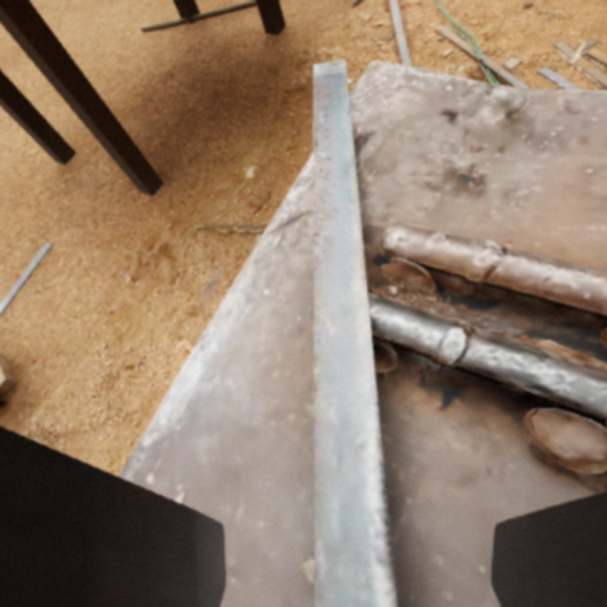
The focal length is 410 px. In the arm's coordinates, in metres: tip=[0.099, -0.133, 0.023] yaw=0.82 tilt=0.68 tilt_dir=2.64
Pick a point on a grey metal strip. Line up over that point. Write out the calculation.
Grey metal strip: at (343, 559)
Where the gripper would land: (376, 544)
Gap right in the image: about -0.008 m
Gap up in the image: about -0.003 m
Image right, in the arm's axes = (cos(yaw), sin(yaw)) = (cos(0.82), sin(0.82)) = (0.682, 0.731)
Image up, in the arm's axes = (-sin(yaw), cos(yaw)) = (-0.731, 0.682)
Move = gap right * image right + gap up * image up = -0.008 * (0.682, 0.731) + (-0.003) * (-0.731, 0.682) = (-0.003, -0.008) m
Goal = tip + move = (0.099, -0.133) + (-0.003, -0.008) = (0.096, -0.141) m
Length of the move = sqrt((-0.003)^2 + (-0.008)^2) = 0.009 m
Lined up to begin with (within 0.02 m)? 0.009 < 0.02, so yes
